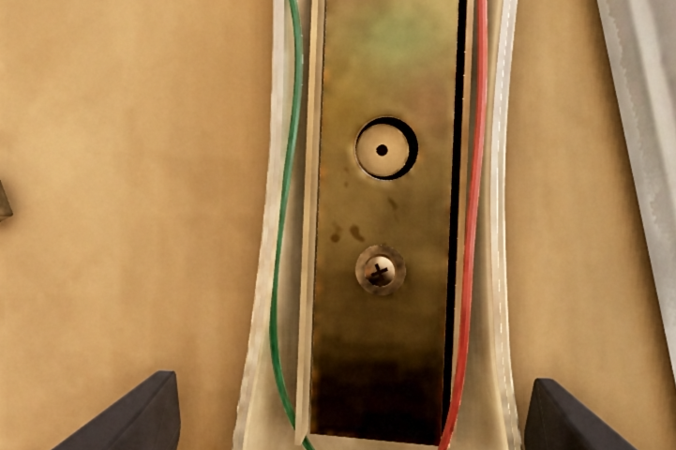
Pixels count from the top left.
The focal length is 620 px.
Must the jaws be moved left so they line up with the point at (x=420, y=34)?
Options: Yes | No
No
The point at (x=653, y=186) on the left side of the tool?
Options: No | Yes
No
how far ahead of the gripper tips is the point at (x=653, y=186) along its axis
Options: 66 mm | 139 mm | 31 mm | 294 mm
31 mm
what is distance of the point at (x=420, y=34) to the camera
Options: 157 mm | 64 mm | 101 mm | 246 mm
101 mm
